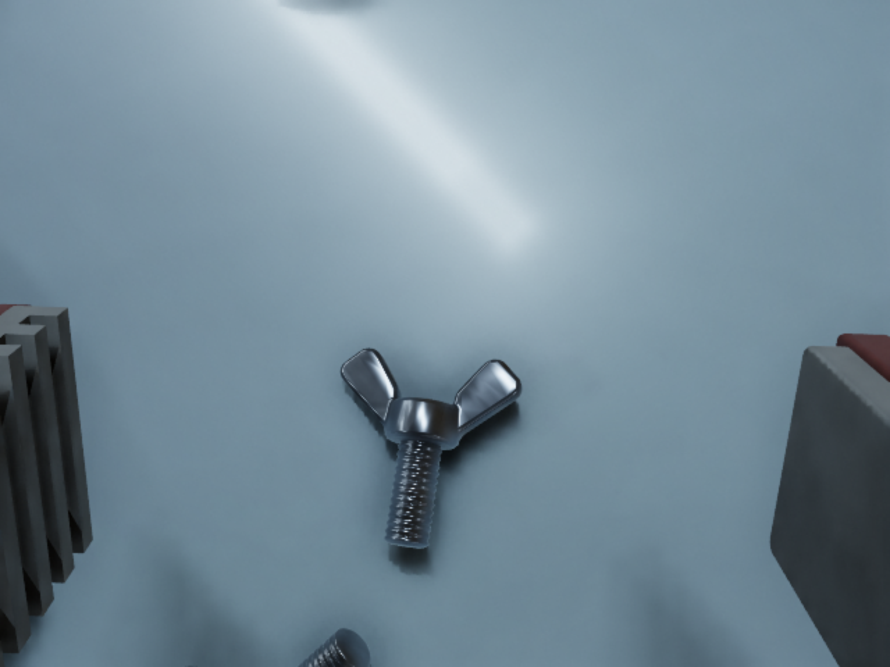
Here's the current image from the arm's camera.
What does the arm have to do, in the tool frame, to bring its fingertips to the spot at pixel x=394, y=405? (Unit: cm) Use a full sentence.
It's 0.6 cm to the left, 1.7 cm down and 4.4 cm forward.
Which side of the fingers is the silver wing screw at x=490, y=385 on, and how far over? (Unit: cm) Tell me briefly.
0.7 cm to the right, more or less.
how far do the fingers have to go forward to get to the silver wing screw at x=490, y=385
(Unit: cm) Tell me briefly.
That'd be 4.5 cm.
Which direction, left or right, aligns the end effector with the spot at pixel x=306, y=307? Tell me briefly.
The spot at pixel x=306, y=307? left.
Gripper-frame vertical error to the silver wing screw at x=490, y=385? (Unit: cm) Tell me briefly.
You'd move 1.5 cm down.
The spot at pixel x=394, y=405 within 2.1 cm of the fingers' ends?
no
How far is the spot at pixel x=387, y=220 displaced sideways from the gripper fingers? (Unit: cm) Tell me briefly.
It comes to 0.7 cm to the left.
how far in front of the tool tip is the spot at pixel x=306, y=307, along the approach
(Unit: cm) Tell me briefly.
Still 5.7 cm.
